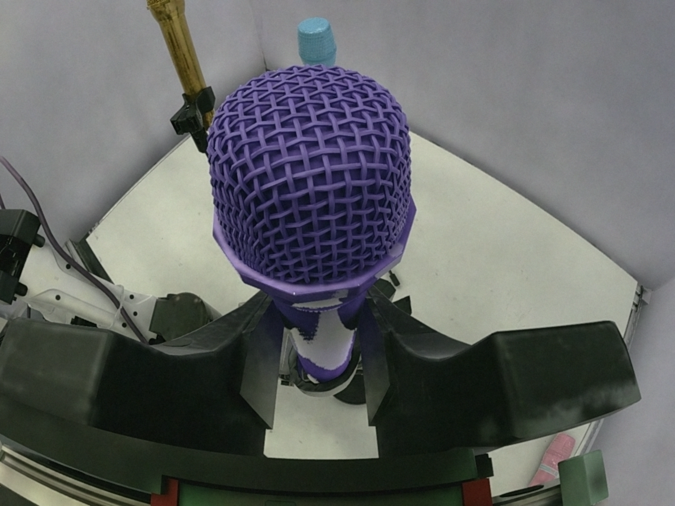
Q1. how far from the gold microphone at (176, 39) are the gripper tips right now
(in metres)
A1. Something like 0.381 m.

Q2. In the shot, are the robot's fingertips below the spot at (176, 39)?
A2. Yes.

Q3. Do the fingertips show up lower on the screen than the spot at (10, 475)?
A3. No.

